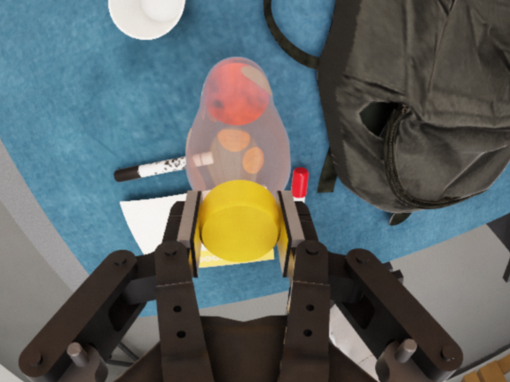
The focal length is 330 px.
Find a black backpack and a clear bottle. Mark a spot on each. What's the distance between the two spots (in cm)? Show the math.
Black backpack: pixel (409, 77), depth ~ 33.5 cm
Clear bottle: pixel (239, 157), depth ~ 15.9 cm
Difference across the image ~ 22.1 cm
Depth difference = 33.5 - 15.9 = 17.6 cm
Straight-line distance = sqrt(difference across the image**2 + depth difference**2) = sqrt(22.1**2 + 17.6**2) = 28.3 cm
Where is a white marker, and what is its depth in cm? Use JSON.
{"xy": [141, 173], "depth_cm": 43.7}
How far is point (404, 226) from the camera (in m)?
0.515
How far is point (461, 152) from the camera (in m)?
0.377
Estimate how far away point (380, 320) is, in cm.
9.4
